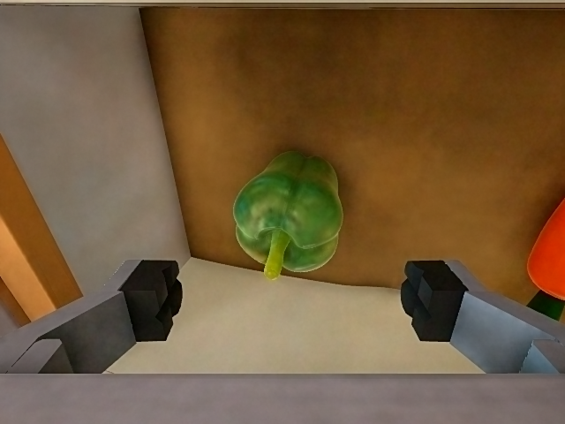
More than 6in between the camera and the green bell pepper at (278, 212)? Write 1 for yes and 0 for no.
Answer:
0
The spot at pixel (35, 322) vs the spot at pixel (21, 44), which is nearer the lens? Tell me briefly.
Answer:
It's the spot at pixel (35, 322).
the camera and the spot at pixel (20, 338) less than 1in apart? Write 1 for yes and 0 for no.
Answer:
0
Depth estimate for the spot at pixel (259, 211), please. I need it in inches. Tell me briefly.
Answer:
Around 4.8in.
